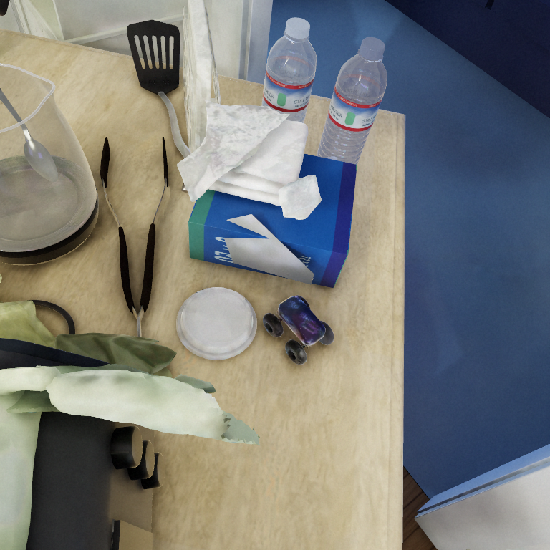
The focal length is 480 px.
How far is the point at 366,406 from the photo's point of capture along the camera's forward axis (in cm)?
52.0

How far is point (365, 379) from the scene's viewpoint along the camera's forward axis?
53.8 cm

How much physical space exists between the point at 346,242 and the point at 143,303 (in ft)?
0.79

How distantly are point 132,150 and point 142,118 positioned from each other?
0.07m

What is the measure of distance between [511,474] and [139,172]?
2.809ft

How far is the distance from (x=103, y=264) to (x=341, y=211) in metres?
0.30

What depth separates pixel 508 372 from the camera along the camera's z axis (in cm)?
157.9

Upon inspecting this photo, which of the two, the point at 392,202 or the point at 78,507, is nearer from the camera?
the point at 78,507

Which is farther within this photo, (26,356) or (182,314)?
(182,314)

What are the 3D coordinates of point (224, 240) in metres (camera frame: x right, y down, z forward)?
(-0.059, -0.040, 0.556)

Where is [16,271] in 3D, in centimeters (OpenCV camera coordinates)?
(-30.3, -0.5, 55.7)

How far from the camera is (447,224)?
1.92 meters

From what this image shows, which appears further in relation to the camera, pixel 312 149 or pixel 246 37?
pixel 246 37

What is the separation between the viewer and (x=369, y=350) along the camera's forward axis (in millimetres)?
558

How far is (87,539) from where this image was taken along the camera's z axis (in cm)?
28.5

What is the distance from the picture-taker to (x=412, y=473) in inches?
53.63

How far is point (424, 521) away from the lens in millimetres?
1256
